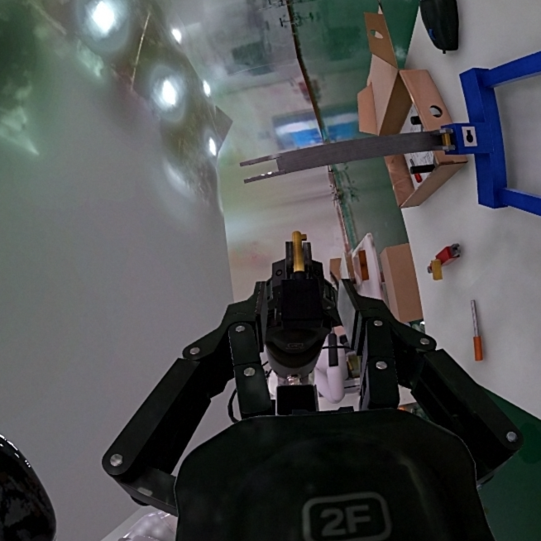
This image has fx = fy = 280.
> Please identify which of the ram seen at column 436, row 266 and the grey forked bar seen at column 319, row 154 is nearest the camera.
The grey forked bar.
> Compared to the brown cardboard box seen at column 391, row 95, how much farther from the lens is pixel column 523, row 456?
18.1 in.
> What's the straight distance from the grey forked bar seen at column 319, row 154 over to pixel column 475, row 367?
17.2 in.
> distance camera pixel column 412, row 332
4.1 in.
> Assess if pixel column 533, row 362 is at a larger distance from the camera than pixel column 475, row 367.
No.
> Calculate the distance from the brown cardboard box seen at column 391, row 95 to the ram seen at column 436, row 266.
12.7 in.
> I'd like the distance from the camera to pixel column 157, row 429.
2.7 in.
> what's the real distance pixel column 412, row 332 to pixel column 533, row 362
11.5 in.
